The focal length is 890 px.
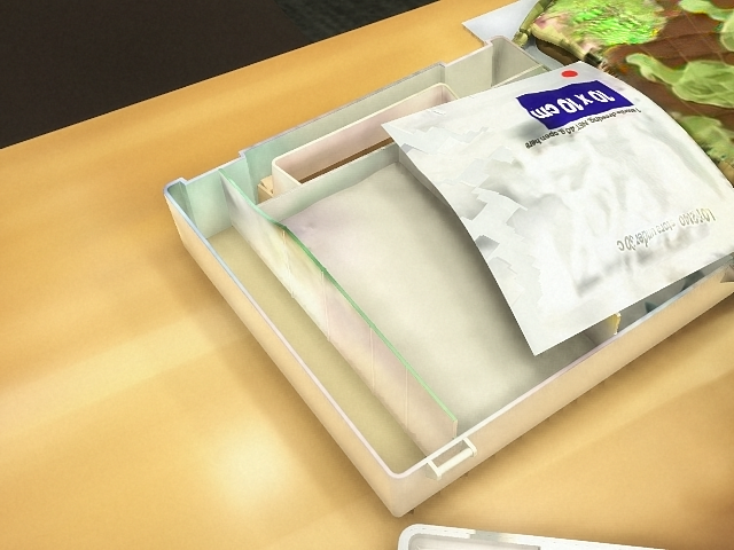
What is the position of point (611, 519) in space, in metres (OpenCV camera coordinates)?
(0.103, 0.103, 0.375)

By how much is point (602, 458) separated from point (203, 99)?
33.0cm

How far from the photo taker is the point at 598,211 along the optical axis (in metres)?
0.404

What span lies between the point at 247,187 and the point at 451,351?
0.500 ft

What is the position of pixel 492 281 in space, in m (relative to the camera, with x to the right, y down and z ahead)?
(0.059, 0.003, 0.422)

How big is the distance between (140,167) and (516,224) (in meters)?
0.238

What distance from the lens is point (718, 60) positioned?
0.536m

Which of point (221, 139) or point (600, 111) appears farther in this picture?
point (221, 139)

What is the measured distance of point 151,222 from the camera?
0.494 metres

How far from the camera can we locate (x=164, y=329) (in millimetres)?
446

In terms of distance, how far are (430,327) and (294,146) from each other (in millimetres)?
141

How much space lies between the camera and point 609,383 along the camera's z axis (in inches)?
16.50

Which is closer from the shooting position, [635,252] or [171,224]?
[635,252]

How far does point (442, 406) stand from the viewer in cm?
35.1

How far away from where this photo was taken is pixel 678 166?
1.382ft

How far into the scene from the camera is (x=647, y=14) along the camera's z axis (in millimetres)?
572

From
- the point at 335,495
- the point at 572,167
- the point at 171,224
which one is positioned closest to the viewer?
the point at 335,495
